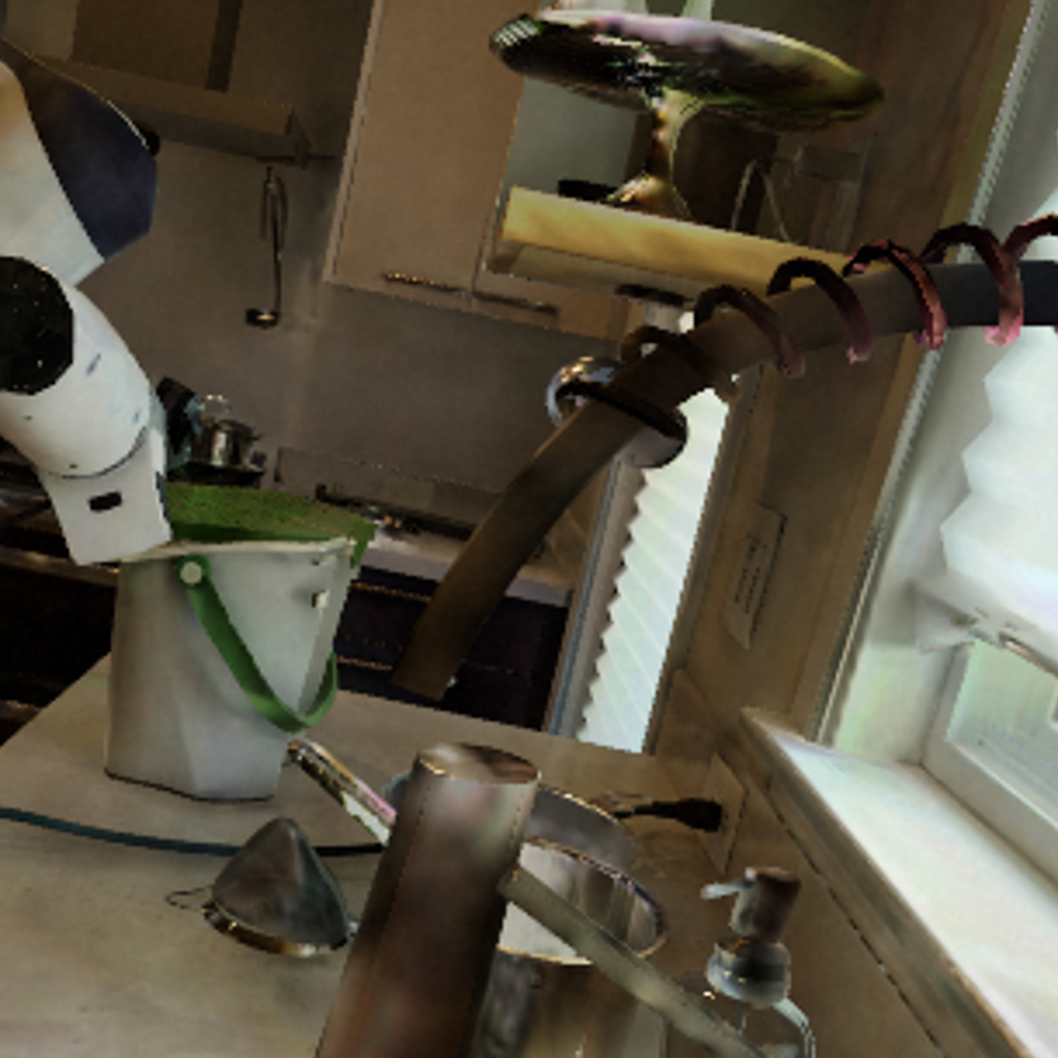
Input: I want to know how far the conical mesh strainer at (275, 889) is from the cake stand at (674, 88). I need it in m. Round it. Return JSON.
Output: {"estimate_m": 0.68}
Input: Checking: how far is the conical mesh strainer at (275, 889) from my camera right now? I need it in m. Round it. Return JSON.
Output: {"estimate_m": 0.85}
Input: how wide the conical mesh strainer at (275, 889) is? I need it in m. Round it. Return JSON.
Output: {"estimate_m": 0.09}
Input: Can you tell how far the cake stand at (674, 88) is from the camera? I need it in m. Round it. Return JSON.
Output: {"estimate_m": 1.00}
